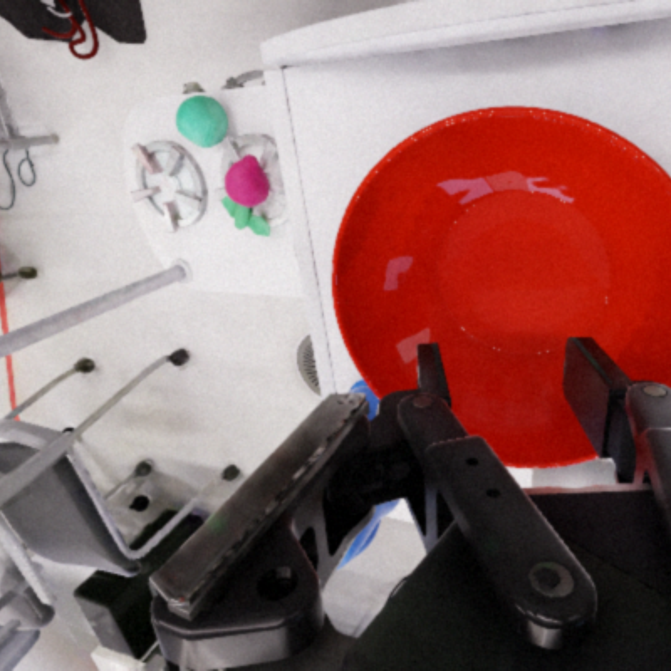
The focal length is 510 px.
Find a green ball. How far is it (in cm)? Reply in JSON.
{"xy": [207, 123], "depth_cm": 68.3}
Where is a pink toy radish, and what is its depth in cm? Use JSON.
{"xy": [244, 195], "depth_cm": 68.9}
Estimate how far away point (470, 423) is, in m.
0.266
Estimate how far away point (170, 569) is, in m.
0.074
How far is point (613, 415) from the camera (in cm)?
13.0
